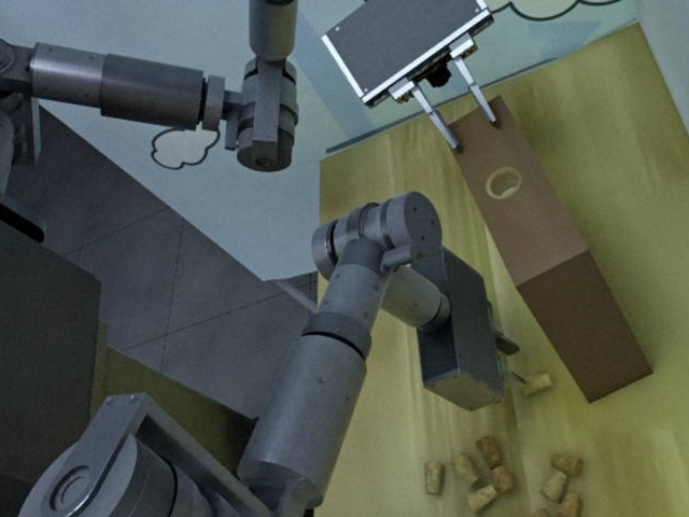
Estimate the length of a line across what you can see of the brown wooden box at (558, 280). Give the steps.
Real size ≈ 34.1 cm
Edge pixels: (464, 115), (620, 388)
Apparent size = √((620 - 464)² + (388 - 115)²) = 314 px
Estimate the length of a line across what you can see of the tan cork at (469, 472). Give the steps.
Real size ≈ 4.1 cm
Edge pixels: (455, 456), (479, 484)
Apparent size = √((479 - 455)² + (484 - 456)²) = 37 px
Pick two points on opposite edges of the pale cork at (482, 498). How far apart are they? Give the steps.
Real size ≈ 3.7 cm
Edge pixels: (467, 506), (497, 491)
Apparent size = √((497 - 467)² + (506 - 491)²) = 34 px
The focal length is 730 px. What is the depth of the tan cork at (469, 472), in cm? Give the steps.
Depth = focal length × real size / apparent size = 730 × 4.1 / 37 = 80.9 cm
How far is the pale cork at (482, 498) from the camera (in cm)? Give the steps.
Depth = focal length × real size / apparent size = 730 × 3.7 / 34 = 79.4 cm
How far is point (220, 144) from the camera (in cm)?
132.6
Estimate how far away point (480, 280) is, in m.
0.811
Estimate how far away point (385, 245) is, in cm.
58.6
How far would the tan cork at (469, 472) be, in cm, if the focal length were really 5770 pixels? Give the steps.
Depth = focal length × real size / apparent size = 5770 × 4.1 / 37 = 639.4 cm
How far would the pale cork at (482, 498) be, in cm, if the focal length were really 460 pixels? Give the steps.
Depth = focal length × real size / apparent size = 460 × 3.7 / 34 = 50.1 cm
